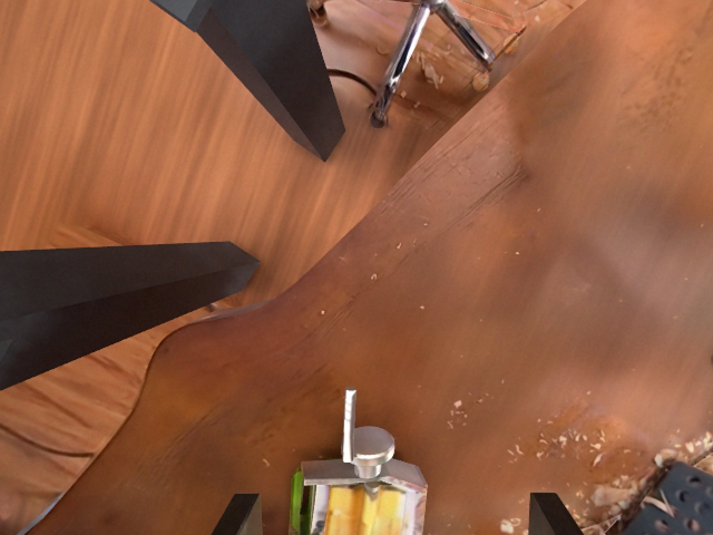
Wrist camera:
### The office chair at (x=422, y=17) or the surface at (x=144, y=289): which one is nearer the camera? Answer in a sentence.
The surface at (x=144, y=289) is closer to the camera.

### Need depth of the surface at (x=156, y=256) from the camera. Answer in a sentence.
I'd estimate 0.633 m.

### How far off is the surface at (x=225, y=275) from the office chair at (x=422, y=17)? Tell me briefly.
Just about 0.818 m.

### What's the distance to the surface at (x=410, y=478) from the camera position? Tell me briefly.
Looks like 0.219 m.

### the depth at the surface at (x=703, y=490)? Tell me briefly.
Looks like 0.211 m.

### Is the surface at (x=225, y=275) less than 2 m from the camera?
yes

